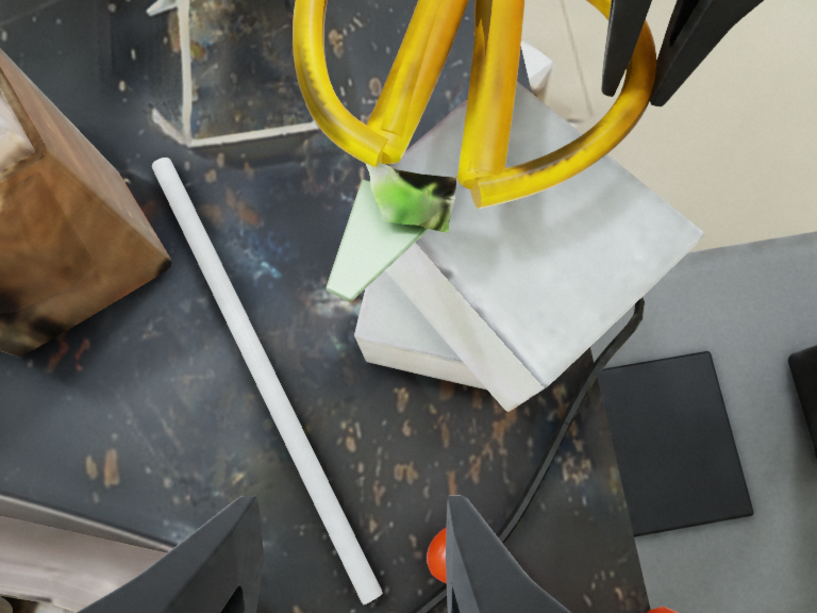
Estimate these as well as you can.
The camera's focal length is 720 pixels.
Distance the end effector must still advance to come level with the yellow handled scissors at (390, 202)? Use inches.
3.1 inches forward.
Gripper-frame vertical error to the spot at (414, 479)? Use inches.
5.1 inches down.
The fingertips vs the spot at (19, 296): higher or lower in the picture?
Lower.
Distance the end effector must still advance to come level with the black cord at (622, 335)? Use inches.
8.8 inches forward.
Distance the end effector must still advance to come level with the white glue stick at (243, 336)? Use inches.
8.4 inches forward.
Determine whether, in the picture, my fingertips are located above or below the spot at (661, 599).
Above.
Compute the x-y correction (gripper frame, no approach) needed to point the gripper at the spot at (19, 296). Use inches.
6.1 inches left / 1.4 inches down.
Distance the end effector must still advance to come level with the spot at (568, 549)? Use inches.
6.4 inches forward.
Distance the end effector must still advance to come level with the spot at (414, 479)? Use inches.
7.1 inches forward.
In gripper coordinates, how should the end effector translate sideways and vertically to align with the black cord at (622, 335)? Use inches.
4.6 inches right / 3.0 inches down.
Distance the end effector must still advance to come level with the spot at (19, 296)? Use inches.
7.1 inches forward.
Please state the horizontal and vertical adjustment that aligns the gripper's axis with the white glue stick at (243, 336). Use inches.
2.8 inches left / 2.8 inches down.
